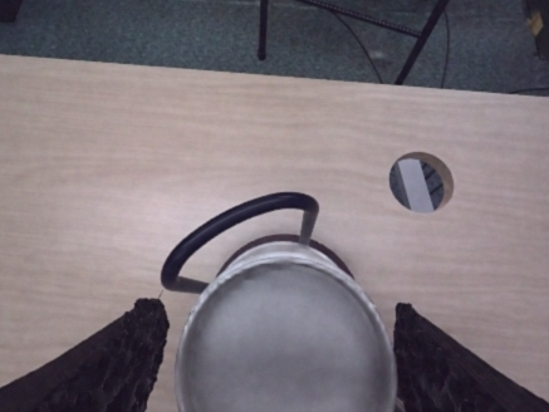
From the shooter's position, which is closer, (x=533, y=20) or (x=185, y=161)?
(x=185, y=161)

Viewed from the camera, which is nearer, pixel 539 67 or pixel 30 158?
pixel 30 158

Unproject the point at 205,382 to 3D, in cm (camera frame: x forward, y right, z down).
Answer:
(9.3, -2.0, 5.0)

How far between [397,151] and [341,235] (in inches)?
3.33

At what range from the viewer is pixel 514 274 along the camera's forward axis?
0.777 ft

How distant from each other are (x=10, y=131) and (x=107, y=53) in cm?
93.0

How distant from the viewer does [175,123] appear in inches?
10.56

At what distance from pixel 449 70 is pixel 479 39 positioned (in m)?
0.160

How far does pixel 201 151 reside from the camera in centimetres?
26.2

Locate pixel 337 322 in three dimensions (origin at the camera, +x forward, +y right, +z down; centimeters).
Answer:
(9.4, 1.8, 3.4)

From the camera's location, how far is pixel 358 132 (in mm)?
263

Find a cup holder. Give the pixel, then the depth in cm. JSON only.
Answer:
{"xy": [191, 241], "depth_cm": 11.4}

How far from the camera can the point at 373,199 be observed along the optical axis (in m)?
0.251

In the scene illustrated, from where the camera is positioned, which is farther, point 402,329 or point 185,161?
point 185,161

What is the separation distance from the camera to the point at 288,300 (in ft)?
0.316

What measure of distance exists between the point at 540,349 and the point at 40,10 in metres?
1.505

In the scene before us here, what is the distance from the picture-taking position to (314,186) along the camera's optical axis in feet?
0.833

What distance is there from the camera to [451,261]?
9.43 inches
